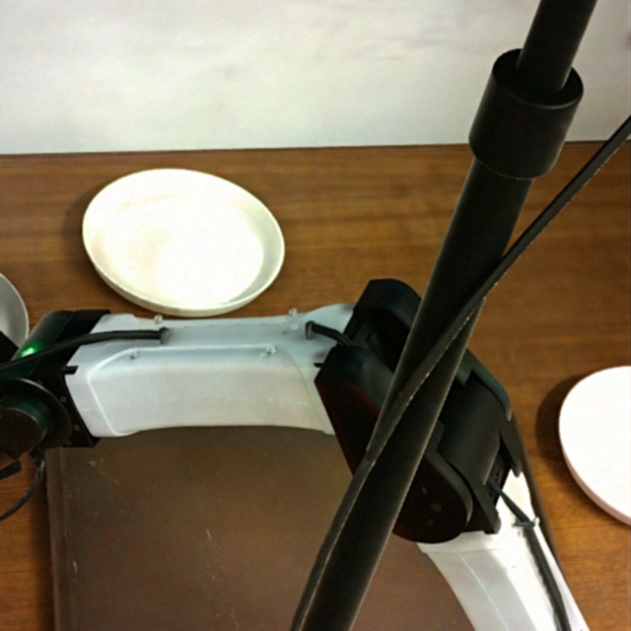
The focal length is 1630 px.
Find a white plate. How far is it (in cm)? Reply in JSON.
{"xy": [177, 259], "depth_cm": 149.7}
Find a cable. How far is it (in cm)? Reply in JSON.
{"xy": [572, 187], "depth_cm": 59.9}
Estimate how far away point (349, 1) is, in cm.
153.0
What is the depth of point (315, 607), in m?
0.80
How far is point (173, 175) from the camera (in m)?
1.55
